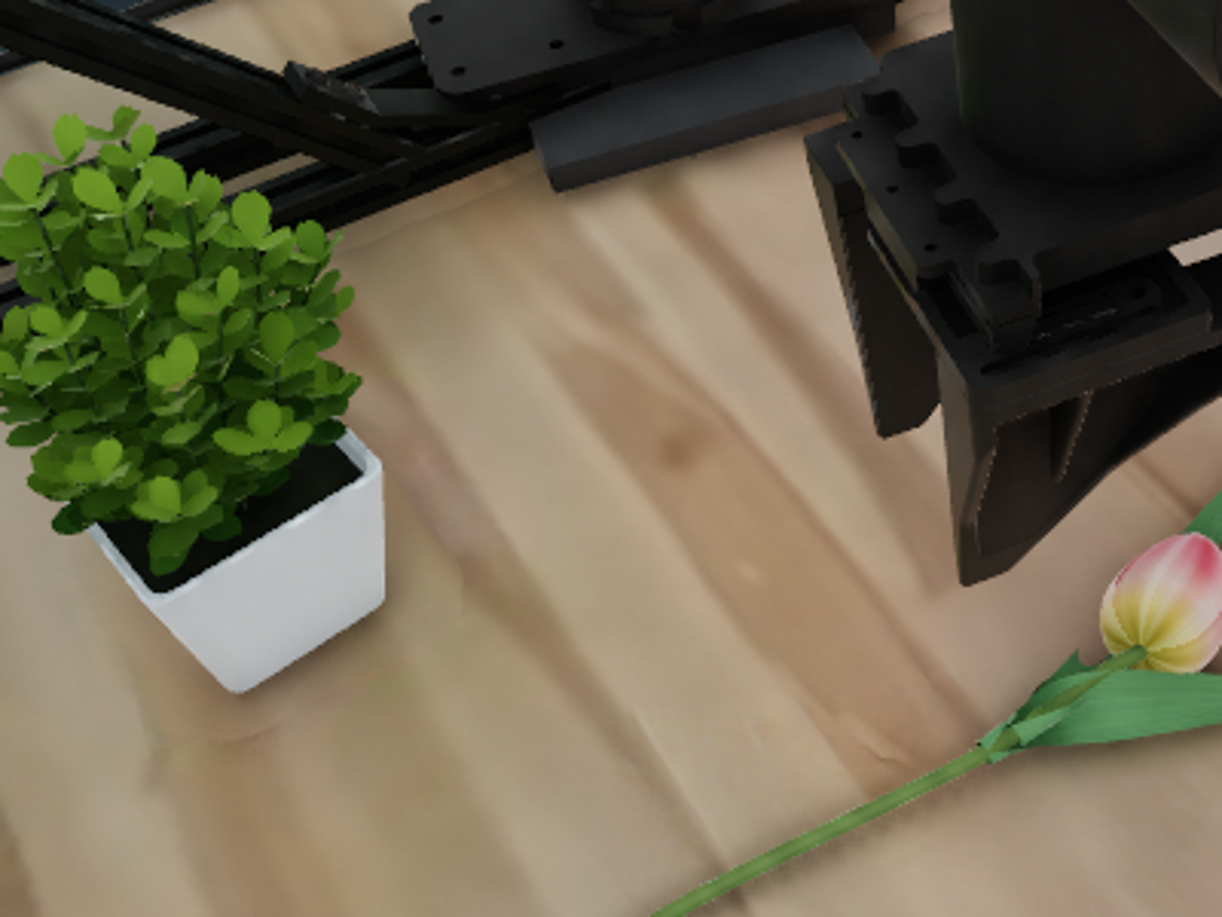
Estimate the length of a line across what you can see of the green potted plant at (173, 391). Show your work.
Real size ~ 16.9 cm
Edges: (128, 104), (220, 684)
Size in pixels = sqrt((220 - 128)**2 + (684 - 104)**2) = 587 px
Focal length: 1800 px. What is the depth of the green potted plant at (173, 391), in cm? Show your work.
Depth = focal length * real size / size in pixels = 1800 * 16.9 / 587 = 51.8 cm
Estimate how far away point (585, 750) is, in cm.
52.3
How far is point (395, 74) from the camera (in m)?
0.730
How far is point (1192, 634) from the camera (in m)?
0.505
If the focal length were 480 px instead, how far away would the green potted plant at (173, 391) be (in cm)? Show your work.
Depth = focal length * real size / size in pixels = 480 * 16.9 / 587 = 13.8 cm
